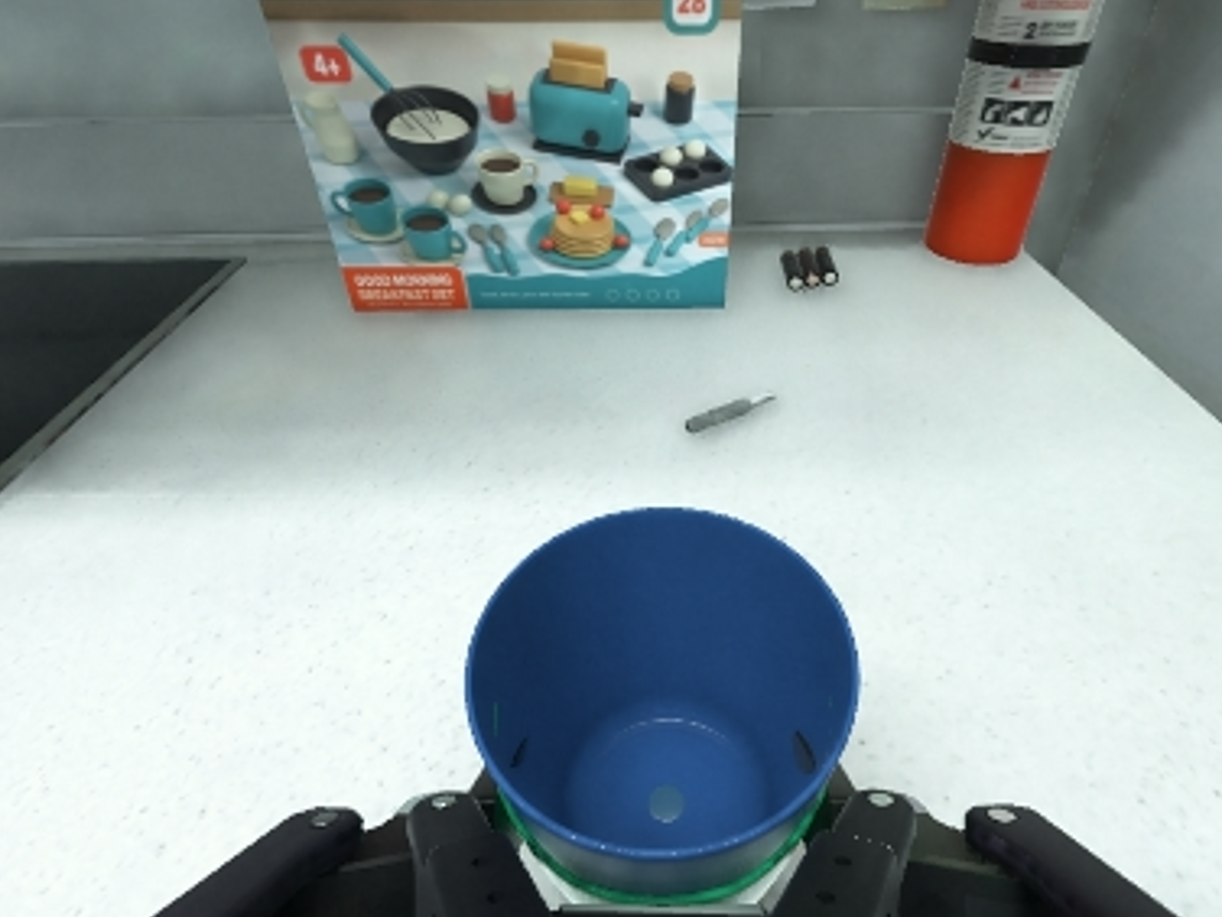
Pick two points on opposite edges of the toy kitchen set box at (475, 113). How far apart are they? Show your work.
Actual size ≈ 28.4 cm
Endpoints: (292, 113), (737, 113)
Apparent size = 737 - 292 = 445 px
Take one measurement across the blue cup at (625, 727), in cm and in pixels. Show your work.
Actual size ≈ 7.8 cm
Endpoints: (526, 827), (799, 554)
Apparent size = √((799 - 526)² + (827 - 554)²) = 386 px
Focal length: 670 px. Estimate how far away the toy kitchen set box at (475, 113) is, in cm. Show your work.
Distance from the camera = focal length · actual size / apparent size = 670 · 28.4 / 445 = 42.8 cm
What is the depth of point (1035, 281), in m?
0.558
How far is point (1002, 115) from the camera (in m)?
0.510
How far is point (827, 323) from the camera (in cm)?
50.3
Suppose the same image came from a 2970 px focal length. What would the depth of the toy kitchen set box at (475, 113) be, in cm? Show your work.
Distance from the camera = focal length · actual size / apparent size = 2970 · 28.4 / 445 = 189.5 cm
